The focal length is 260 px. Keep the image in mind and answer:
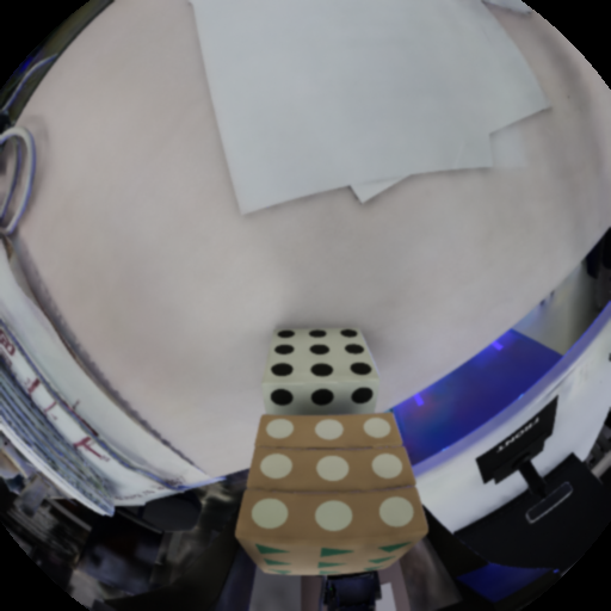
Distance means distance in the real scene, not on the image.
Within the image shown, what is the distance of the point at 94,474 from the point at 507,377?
724 mm

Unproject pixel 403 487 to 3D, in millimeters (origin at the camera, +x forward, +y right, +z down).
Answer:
(66, 32, 60)

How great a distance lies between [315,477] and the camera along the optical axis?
0.236 ft

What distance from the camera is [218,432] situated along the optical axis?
208 millimetres

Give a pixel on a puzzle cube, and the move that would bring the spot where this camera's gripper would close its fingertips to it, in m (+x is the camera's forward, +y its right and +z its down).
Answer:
(303, 510), offset (-0.032, -0.010, -0.016)

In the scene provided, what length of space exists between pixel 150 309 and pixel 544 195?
0.32 m

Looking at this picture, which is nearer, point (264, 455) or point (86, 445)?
point (264, 455)

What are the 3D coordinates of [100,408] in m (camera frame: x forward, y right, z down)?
(0.182, -0.201, 0.101)

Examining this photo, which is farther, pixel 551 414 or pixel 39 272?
pixel 551 414

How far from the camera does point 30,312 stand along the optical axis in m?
0.14

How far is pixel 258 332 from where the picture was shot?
16.9 centimetres

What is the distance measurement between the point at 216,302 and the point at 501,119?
0.24 m

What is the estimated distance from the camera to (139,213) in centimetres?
13.7

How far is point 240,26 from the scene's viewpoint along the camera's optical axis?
3.54 inches

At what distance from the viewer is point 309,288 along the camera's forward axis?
6.24 inches

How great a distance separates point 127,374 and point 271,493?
189 millimetres

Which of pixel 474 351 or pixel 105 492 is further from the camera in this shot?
pixel 105 492

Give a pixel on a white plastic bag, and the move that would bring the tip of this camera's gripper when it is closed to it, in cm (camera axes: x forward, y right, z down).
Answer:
(161, 466), offset (13.2, -17.5, 10.8)

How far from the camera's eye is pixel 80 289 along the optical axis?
155 mm
